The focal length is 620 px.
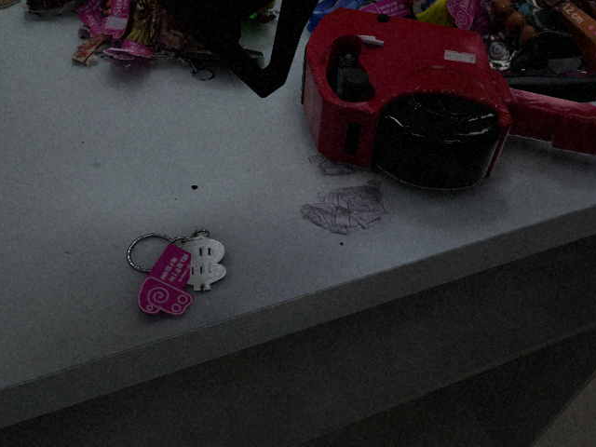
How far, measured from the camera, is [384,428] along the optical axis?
131.1 cm

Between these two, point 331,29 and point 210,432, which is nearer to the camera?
point 331,29

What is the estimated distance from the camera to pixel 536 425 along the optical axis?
1136 millimetres

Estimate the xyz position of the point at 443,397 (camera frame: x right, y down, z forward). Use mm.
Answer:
(322, 384, 1367)

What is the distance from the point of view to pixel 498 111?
0.401 m

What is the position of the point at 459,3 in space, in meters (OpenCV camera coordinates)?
(0.131, -0.179, 0.502)

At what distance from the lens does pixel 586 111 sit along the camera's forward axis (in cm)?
41.9

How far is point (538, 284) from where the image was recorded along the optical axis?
2.868 feet

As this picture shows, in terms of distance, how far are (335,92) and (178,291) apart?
171mm

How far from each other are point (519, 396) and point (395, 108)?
0.932 meters

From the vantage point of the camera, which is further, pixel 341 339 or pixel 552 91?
pixel 341 339

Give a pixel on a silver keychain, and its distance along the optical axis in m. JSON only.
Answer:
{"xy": [153, 294], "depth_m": 0.344}

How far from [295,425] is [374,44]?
1.513 feet

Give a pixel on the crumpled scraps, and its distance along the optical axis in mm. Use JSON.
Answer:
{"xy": [361, 207], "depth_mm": 401}

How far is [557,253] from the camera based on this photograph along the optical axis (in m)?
0.914

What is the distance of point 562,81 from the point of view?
1.475ft

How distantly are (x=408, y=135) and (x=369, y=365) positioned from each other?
17.85 inches

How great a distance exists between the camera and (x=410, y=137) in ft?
1.268

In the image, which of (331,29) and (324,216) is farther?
(331,29)

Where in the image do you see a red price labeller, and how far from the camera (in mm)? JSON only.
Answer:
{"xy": [401, 79], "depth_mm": 416}
